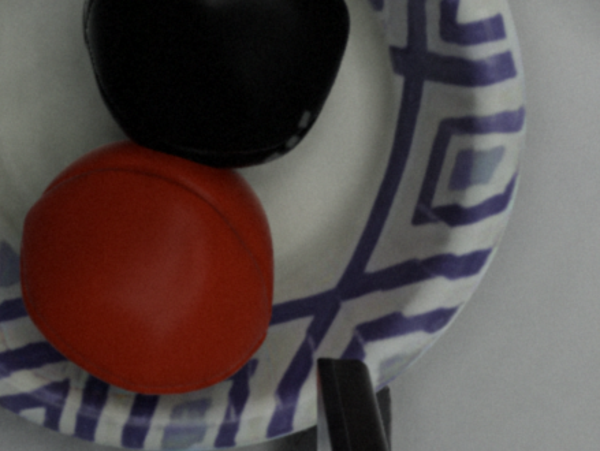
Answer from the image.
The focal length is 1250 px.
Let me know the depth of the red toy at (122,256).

About 25.1 cm.

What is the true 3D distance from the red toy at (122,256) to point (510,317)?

It comes to 11.5 cm.

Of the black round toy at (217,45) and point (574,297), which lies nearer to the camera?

The black round toy at (217,45).

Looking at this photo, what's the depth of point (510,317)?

That's 32.2 cm.

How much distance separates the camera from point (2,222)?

Depth: 29.8 cm.

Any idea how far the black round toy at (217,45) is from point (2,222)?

8.5 cm or so.

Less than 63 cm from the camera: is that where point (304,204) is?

yes

